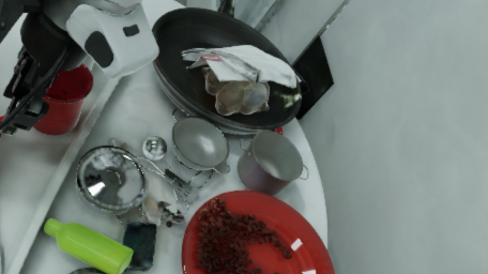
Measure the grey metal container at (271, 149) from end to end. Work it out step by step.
Physical size ≈ 10.9 cm
Edge pixels: (238, 176), (296, 148)
Size in the image = √((296 − 238)² + (176 − 148)²) = 64 px
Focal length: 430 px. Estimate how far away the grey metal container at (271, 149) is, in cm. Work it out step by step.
Depth = focal length × physical size ÷ size in the image = 430 × 10.9 ÷ 64 = 73.2 cm
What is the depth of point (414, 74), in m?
0.76
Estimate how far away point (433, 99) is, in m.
0.70
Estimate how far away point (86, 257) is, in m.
0.47
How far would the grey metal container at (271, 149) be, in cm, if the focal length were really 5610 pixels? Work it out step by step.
Depth = focal length × physical size ÷ size in the image = 5610 × 10.9 ÷ 64 = 955.5 cm
